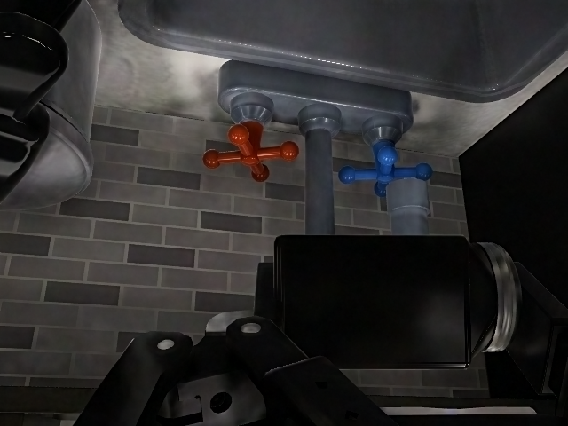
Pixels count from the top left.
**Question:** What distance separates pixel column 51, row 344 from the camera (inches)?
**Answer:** 12.6 in

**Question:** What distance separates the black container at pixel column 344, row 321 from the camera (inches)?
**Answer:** 5.5 in

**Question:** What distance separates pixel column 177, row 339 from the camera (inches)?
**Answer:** 4.6 in

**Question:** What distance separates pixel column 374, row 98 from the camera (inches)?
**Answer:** 13.8 in

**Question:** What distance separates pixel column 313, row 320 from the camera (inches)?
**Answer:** 5.5 in

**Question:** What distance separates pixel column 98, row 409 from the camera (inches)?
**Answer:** 3.8 in

